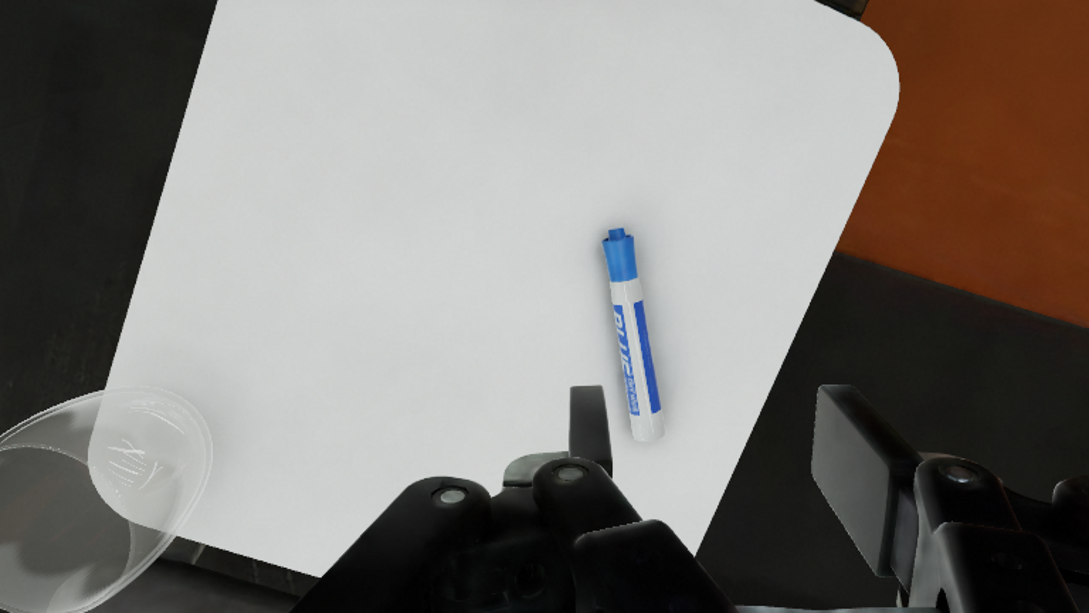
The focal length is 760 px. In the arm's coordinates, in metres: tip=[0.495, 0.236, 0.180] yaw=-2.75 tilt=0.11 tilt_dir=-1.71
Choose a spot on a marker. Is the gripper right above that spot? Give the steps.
Marker: pixel (648, 409)
Where the gripper would land: (592, 262)
Error right in the image ≈ 0.030 m
Error up in the image ≈ -0.080 m
Image right, in the arm's axes = (cos(yaw), sin(yaw)) = (cos(-2.75), sin(-2.75)) = (-0.924, -0.382)
Image up, in the arm's axes = (-sin(yaw), cos(yaw)) = (0.382, -0.924)
Move = error right × image right + error up × image up = 0.030 × (-0.924, -0.382) + (-0.080) × (0.382, -0.924) = (-0.058, 0.062) m
Goal = tip + move = (0.495, 0.236) + (-0.058, 0.062) = (0.437, 0.298) m
Distance to move = √((-0.058)² + 0.062²) = 0.085 m
Lined up (within 0.02 m)? 0.085 ≥ 0.02, so no
